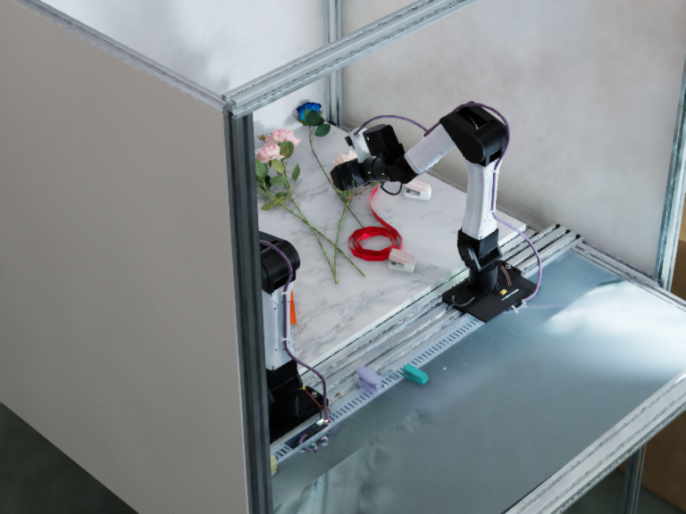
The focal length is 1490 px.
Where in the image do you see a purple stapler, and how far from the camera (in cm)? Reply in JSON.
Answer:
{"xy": [365, 379], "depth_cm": 303.4}

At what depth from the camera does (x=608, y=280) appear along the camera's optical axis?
3.34 metres

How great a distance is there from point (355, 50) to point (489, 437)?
1015 millimetres

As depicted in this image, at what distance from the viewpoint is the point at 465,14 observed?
3454 mm

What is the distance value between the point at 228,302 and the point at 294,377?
2.166 feet

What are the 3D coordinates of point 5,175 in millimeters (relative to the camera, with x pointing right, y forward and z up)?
(-604, 2666, 146)

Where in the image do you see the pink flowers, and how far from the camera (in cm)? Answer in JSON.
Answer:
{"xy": [280, 140], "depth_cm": 370.1}

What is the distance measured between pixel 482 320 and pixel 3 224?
3.478 feet

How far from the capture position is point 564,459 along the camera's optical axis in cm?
288.1

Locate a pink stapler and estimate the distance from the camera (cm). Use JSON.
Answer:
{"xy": [400, 262], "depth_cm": 336.1}

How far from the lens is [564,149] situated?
3.41m

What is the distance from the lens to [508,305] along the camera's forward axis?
3.26 m

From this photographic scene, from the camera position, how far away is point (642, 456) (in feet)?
12.00

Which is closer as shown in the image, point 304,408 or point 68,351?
point 68,351

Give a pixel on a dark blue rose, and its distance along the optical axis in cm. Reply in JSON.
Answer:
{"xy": [306, 111], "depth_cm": 381.5}

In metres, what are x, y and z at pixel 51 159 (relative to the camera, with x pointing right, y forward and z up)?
(-0.493, 2.514, 0.165)

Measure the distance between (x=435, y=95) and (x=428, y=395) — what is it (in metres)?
0.92

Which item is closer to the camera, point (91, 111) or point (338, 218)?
point (91, 111)

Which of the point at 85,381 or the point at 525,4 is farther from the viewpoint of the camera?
the point at 525,4

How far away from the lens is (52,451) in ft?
13.27

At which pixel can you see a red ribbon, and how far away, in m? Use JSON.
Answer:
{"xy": [377, 257], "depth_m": 3.398}

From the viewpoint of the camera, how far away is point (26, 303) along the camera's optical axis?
2.84 meters
